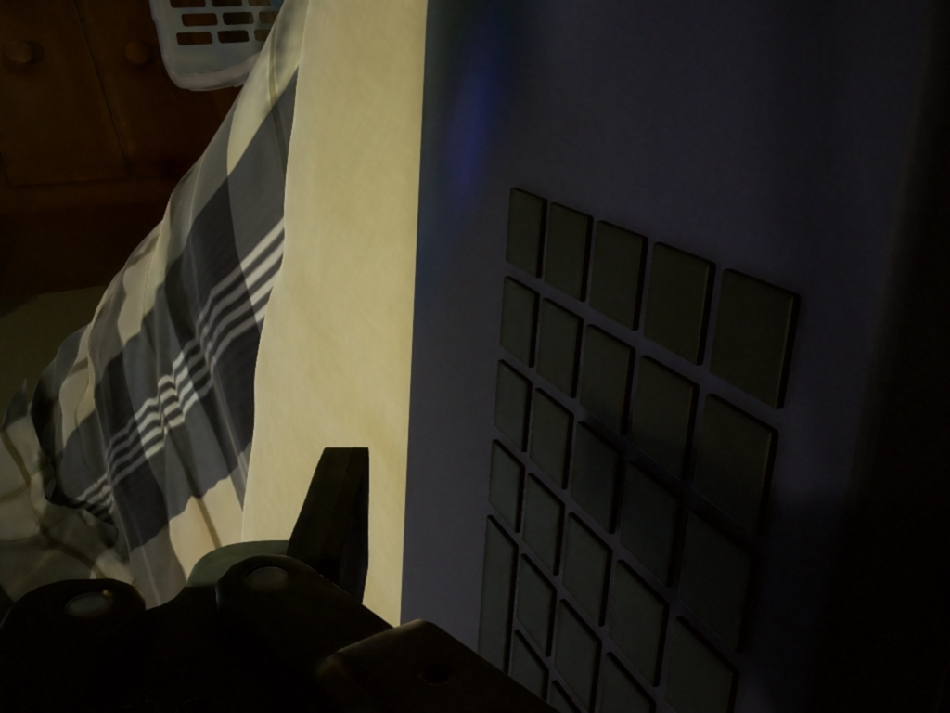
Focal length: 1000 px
Q: Measured only along the gripper's pointing direction, how far away from the fingertips is pixel (430, 63)? I need it in cm.
A: 10.8
Q: Where along the depth axis is pixel (584, 45), counting from the camera? I need it in cm.
A: 18.0
Q: How should the TCP move, along its own three axes, to reach pixel (587, 404)? I need it in cm. Use signs: + is left and up and forward.
A: 0.5, 0.8, 1.4
Q: Is pixel (430, 63) on the gripper's right or left side?
A: left
Q: alignment move for pixel (584, 45)? I need it in cm. Use signs: + is left and up.
A: 0.6, 7.0
Q: Robot, how far up or down in your own frame do you need to shift to line up with pixel (430, 63)? I need it in cm. Positive means up.
A: 6.4
